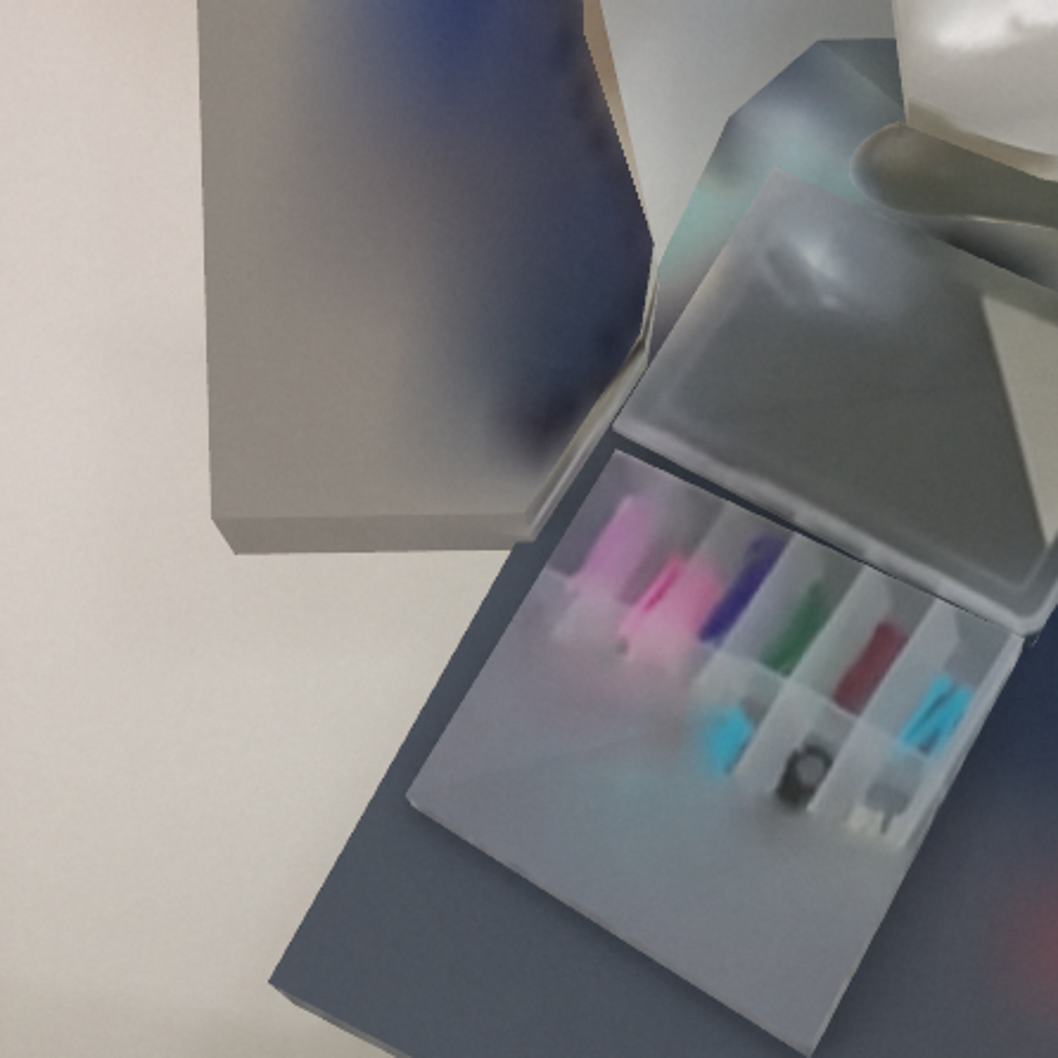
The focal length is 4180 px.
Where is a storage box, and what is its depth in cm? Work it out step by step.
Pixel: (722, 672)
Opposite edges: (606, 929), (976, 256)
Apparent size = √((976 − 606)² + (929 − 256)²) = 768 px
Actual size ≈ 41.2 cm
Distance = focal length × actual size ÷ apparent size = 4180 × 41.2 ÷ 768 = 224.2 cm
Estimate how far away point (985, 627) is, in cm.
219.8
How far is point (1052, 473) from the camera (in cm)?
222.1
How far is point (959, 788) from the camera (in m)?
2.216
